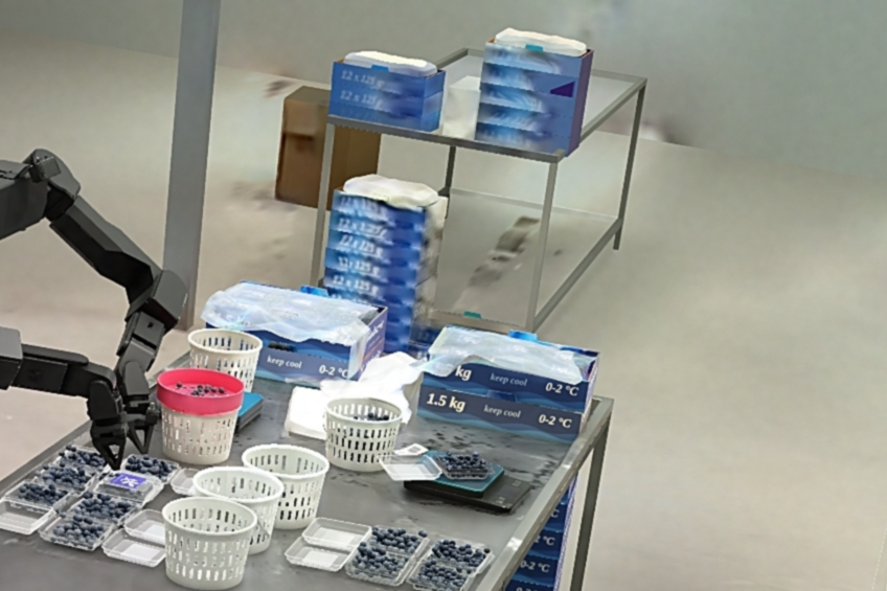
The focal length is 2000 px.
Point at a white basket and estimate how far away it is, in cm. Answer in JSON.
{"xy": [240, 358], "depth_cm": 473.8}
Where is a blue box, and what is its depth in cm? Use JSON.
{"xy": [549, 425], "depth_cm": 477.8}
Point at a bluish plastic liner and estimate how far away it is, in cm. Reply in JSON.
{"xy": [229, 315], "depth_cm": 486.9}
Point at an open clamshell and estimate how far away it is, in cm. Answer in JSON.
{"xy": [133, 548], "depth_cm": 387.7}
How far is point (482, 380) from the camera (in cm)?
477.8
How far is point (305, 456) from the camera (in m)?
4.164
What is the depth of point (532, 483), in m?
4.500
